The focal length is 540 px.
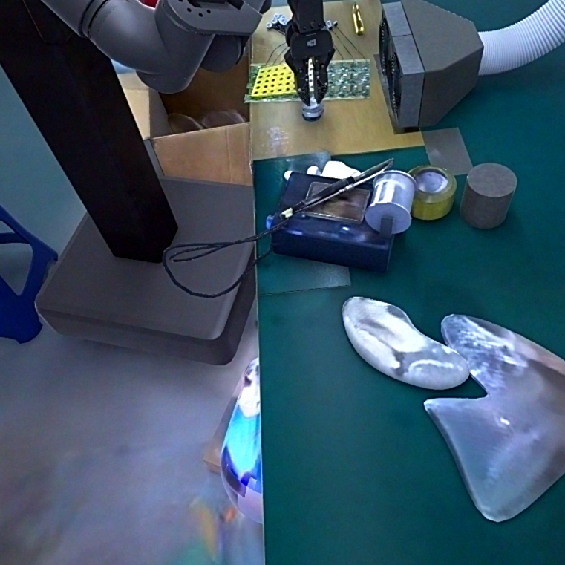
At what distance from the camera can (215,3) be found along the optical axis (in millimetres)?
684

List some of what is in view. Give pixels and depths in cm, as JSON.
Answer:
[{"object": "fume extractor", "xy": [422, 40], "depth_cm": 104.0}, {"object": "yellow round cylinder", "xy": [419, 210], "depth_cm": 93.8}, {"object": "green circuit board panel", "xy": [354, 95], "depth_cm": 116.6}, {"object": "grey cylinder", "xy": [478, 196], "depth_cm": 88.1}, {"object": "translucent plastic bag", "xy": [486, 445], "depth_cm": 72.1}]

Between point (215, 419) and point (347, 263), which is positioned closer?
point (347, 263)

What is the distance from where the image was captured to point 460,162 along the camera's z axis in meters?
1.026

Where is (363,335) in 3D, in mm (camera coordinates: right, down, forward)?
(120, 78, 805)

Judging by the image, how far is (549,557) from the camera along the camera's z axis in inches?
25.47

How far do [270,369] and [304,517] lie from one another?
21.6 cm

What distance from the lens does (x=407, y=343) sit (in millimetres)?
790

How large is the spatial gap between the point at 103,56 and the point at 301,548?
1.031 meters

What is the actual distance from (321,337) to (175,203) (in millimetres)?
1015

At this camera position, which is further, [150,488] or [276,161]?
[150,488]

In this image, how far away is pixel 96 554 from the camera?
4.610 ft

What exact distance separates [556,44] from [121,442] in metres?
1.456

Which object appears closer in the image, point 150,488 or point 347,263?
point 347,263

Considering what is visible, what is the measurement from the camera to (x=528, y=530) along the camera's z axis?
666mm

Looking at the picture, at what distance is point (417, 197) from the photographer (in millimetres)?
921

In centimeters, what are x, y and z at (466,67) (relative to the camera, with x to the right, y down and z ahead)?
(35.3, -41.3, 104.0)

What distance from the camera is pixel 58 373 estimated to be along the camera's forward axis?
5.640ft
